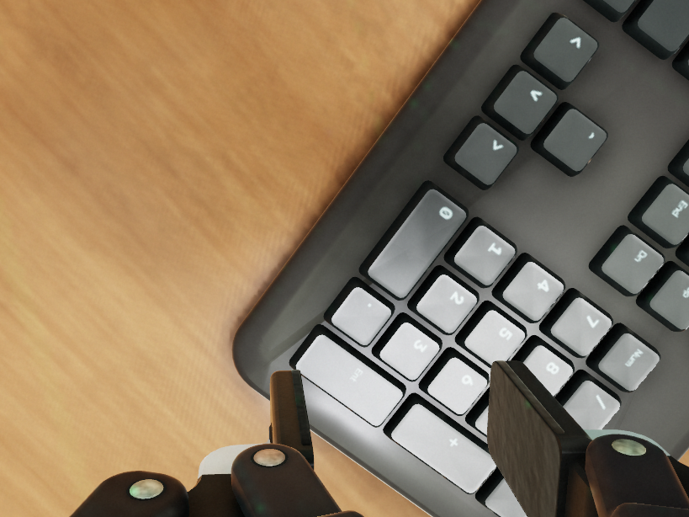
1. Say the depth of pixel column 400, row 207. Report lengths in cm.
24.0
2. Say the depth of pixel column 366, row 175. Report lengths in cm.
24.0
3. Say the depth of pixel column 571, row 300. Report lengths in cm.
24.3
